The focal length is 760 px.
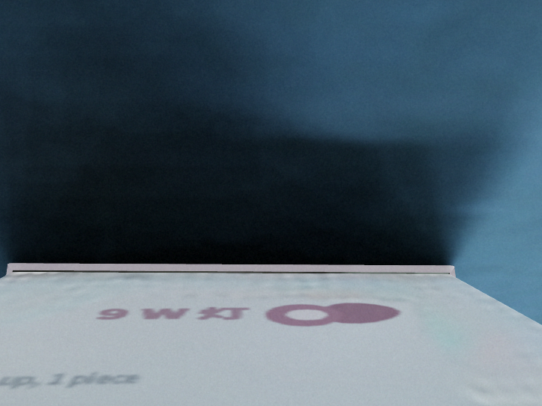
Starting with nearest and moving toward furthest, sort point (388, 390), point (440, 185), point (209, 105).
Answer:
point (388, 390)
point (209, 105)
point (440, 185)

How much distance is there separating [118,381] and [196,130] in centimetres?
4.3

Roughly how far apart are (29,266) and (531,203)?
0.108 m

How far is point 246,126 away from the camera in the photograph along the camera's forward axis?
118 millimetres

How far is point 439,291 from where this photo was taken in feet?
0.508

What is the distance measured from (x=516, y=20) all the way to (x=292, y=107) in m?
0.033

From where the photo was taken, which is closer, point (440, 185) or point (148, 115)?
point (148, 115)

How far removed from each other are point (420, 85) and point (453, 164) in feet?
0.084

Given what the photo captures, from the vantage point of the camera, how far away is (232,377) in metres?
0.095

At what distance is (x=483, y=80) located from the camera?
0.354 feet

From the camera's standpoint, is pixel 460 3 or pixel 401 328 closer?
pixel 460 3

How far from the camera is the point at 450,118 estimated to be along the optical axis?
11.7cm

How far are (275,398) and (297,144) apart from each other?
0.048m

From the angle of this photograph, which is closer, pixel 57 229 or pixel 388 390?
pixel 388 390

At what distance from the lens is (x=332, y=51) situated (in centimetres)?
10.1

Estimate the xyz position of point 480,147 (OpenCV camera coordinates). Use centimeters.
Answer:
(3.4, -0.9, 12.5)

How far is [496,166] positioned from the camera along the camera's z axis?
131 millimetres

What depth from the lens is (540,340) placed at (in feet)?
0.381

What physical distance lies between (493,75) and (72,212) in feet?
0.268

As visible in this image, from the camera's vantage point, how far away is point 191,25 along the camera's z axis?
0.314ft

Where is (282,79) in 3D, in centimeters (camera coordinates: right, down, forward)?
(0.2, -1.7, 10.7)

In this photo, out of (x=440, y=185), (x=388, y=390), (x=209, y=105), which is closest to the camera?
(x=388, y=390)

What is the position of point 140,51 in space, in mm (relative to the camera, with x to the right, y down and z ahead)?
(-17, -20, 100)
